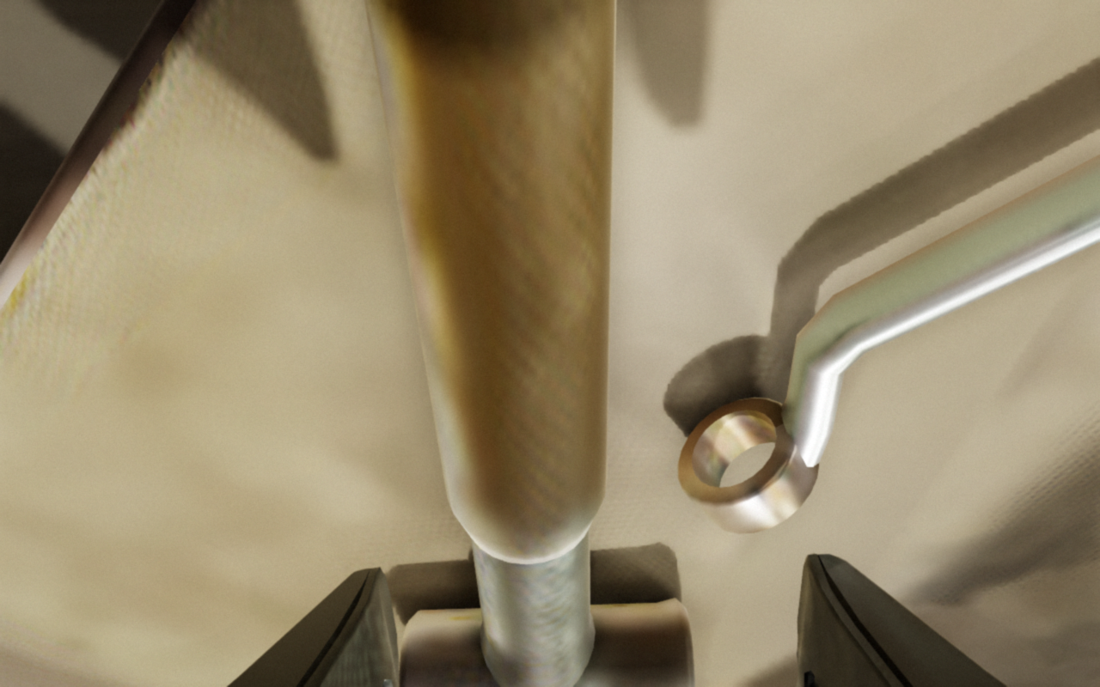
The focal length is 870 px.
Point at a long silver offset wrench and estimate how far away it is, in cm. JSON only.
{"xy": [794, 465], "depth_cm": 14.1}
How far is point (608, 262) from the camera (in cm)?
11.6
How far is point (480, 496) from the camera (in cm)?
13.4
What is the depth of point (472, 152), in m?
0.095
